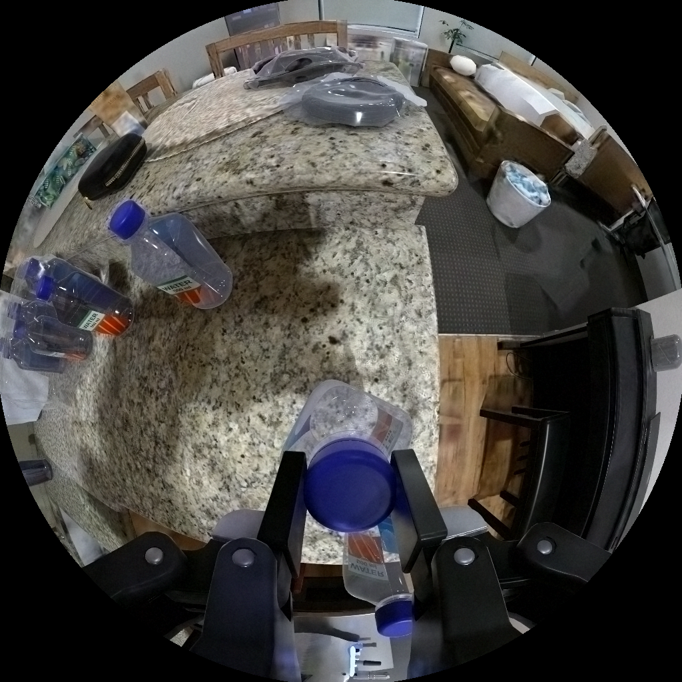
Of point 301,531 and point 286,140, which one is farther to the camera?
point 286,140

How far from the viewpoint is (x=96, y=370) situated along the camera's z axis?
0.271 metres

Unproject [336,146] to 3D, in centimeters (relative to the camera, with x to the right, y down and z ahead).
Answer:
(-0.5, -20.4, 19.0)

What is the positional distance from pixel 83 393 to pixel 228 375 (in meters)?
0.380

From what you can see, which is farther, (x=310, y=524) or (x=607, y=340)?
(x=607, y=340)

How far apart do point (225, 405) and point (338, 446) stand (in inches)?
9.66

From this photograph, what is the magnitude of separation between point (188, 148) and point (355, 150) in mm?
227

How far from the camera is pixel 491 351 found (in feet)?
3.680

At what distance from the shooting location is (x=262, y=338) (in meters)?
0.277

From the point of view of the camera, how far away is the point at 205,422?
0.855 ft

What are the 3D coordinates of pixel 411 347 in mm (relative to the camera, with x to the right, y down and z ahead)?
(83, 7, 274)

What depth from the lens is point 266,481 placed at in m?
0.249

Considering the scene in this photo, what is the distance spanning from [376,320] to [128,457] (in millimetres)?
454

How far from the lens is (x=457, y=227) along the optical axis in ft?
4.084

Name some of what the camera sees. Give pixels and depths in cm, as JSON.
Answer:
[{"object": "water bottle", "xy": [209, 285], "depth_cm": 22.7}, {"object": "woven placemat", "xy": [168, 139], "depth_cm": 20.6}, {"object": "black bench", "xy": [545, 452], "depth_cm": 56.3}, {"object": "clear plastic packaging", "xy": [314, 94], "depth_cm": 17.5}, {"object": "black zip case", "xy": [129, 174], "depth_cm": 18.6}]

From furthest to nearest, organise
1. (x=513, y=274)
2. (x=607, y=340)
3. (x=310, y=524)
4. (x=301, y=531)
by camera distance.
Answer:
(x=513, y=274) → (x=607, y=340) → (x=310, y=524) → (x=301, y=531)

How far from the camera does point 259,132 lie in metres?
0.199

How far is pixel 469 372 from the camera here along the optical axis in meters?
1.106
